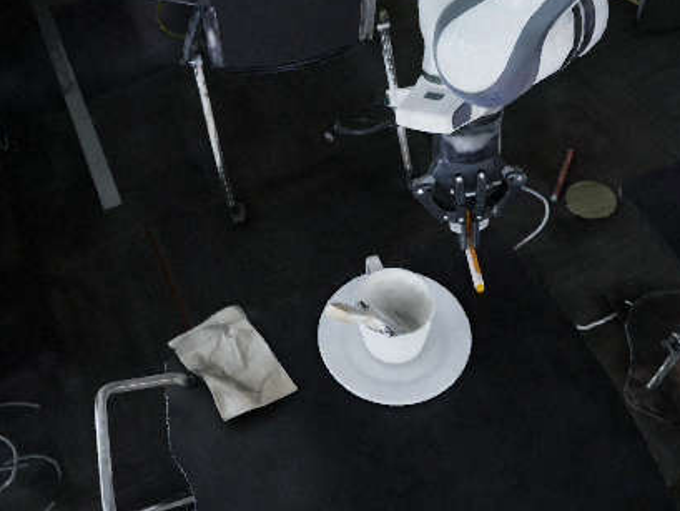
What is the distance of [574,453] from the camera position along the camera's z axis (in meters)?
0.81

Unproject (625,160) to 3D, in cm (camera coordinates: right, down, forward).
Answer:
(76.5, -25.8, 194.2)

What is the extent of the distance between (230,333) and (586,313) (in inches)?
41.86

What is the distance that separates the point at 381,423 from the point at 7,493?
110.1 centimetres

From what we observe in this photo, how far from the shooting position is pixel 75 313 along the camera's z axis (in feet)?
5.79

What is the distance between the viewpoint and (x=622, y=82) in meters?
2.11

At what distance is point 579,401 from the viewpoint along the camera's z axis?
0.84 meters

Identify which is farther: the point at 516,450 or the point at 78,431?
the point at 78,431

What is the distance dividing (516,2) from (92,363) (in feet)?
4.73

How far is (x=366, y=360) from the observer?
34.55 inches

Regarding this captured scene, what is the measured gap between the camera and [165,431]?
157.2 centimetres

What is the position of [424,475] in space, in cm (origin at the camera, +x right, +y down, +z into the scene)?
(9.3, 24.7, 79.9)

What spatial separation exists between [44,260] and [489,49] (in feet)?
5.33

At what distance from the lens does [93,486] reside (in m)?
1.51

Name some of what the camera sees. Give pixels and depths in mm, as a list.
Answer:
- wooden disc [592,207]: 1849 mm
- beige paper napkin [240,373]: 872 mm
- white mug [404,295]: 877 mm

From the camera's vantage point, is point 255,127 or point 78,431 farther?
point 255,127

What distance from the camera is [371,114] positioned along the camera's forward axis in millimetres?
2108
